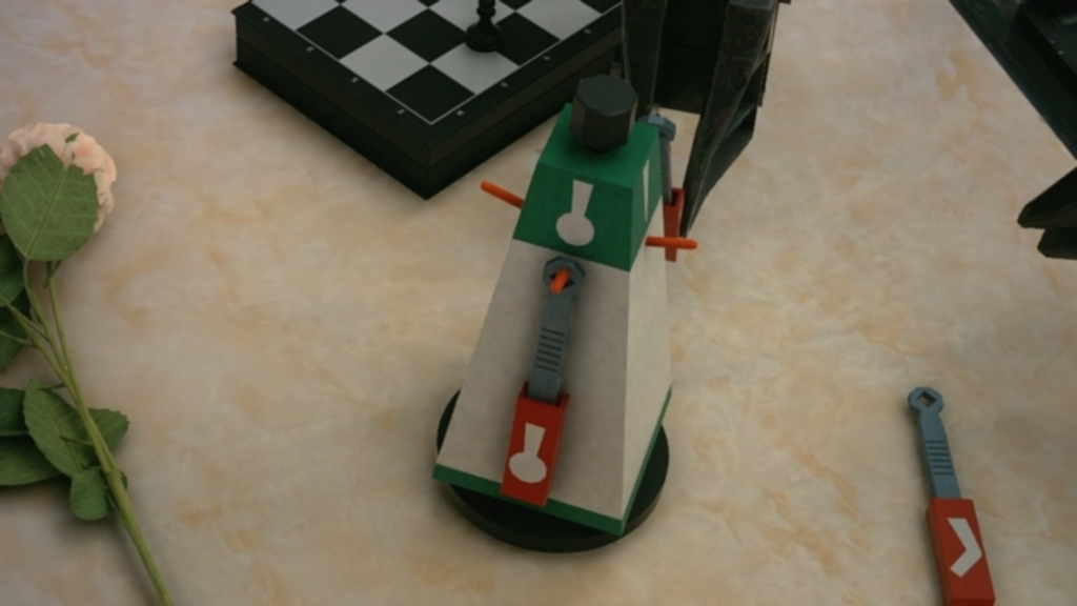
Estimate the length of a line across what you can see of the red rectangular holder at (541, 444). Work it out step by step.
Real span ≈ 2.2 cm
Endpoints: (510, 439), (559, 448)
Span in the image = √((559 − 510)² + (448 − 439)²) = 50 px
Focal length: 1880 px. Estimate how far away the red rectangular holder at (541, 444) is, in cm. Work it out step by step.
Distance = focal length × real span / span in the image = 1880 × 2.2 / 50 = 82.7 cm
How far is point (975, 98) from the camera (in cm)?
113.3
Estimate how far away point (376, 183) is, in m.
1.03
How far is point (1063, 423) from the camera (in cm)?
95.7
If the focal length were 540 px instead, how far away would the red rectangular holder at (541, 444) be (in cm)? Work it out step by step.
Distance = focal length × real span / span in the image = 540 × 2.2 / 50 = 23.8 cm
